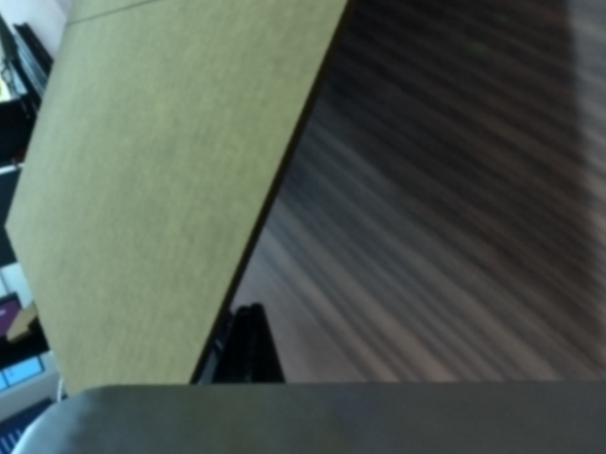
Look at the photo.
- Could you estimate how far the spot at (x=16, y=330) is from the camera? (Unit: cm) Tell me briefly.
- The spot at (x=16, y=330) sits 18.2 cm from the camera.
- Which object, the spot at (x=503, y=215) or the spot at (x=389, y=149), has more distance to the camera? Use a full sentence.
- Comparing the spot at (x=389, y=149) and the spot at (x=503, y=215), the more distant object is the spot at (x=389, y=149).
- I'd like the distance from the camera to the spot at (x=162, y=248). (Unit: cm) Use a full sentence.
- Along the camera's viewing axis, the spot at (x=162, y=248) is 11.5 cm out.
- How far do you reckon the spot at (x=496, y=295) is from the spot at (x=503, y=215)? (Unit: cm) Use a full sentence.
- Measured point to point, the spot at (x=496, y=295) and the spot at (x=503, y=215) are 2.4 cm apart.
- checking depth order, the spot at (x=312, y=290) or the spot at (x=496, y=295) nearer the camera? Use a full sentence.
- Of the spot at (x=312, y=290) and the spot at (x=496, y=295), the shallower in depth is the spot at (x=496, y=295).
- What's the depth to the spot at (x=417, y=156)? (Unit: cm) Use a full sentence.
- The image puts the spot at (x=417, y=156) at a depth of 13.2 cm.
